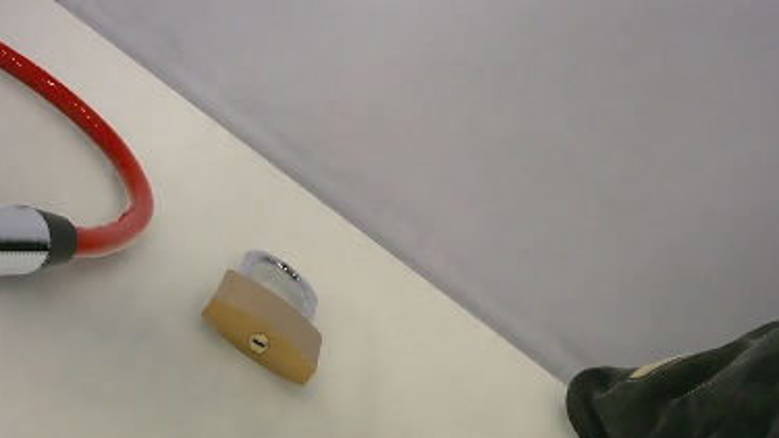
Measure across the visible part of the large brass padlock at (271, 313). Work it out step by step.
True size ≈ 5.7 cm
Endpoints: (222, 277), (319, 349)
Size in pixels = √((319 - 222)² + (349 - 277)²) = 121 px
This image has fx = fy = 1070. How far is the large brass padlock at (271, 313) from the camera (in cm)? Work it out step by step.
Distance = focal length × true size / size in pixels = 1070 × 5.7 / 121 = 50.4 cm
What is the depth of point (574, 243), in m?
0.81
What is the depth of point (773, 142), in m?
0.79
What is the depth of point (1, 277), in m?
0.39
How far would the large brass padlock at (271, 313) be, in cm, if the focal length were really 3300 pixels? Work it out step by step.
Distance = focal length × true size / size in pixels = 3300 × 5.7 / 121 = 155.5 cm
